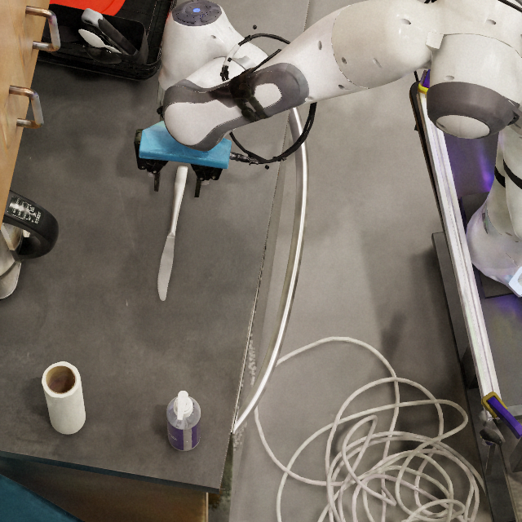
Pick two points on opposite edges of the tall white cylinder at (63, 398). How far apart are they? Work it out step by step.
Real span ≈ 5.4 cm
Endpoints: (46, 402), (82, 394)
Span in pixels = √((82 - 46)² + (402 - 394)²) = 37 px
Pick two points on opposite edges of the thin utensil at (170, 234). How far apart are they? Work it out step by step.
Real span ≈ 21.6 cm
Endpoints: (160, 299), (182, 165)
Span in pixels = √((182 - 160)² + (299 - 165)²) = 136 px
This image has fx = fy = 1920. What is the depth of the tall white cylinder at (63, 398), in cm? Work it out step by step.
Depth = focal length · real span / span in pixels = 1920 · 5.4 / 37 = 280.2 cm
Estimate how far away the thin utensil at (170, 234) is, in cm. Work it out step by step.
Depth = focal length · real span / span in pixels = 1920 · 21.6 / 136 = 304.9 cm
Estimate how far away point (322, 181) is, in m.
3.886
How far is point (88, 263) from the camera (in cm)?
289.9
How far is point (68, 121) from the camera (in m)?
2.976
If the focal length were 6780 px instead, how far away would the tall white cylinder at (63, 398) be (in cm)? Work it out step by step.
Depth = focal length · real span / span in pixels = 6780 · 5.4 / 37 = 989.5 cm
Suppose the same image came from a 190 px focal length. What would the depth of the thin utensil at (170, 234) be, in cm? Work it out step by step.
Depth = focal length · real span / span in pixels = 190 · 21.6 / 136 = 30.2 cm
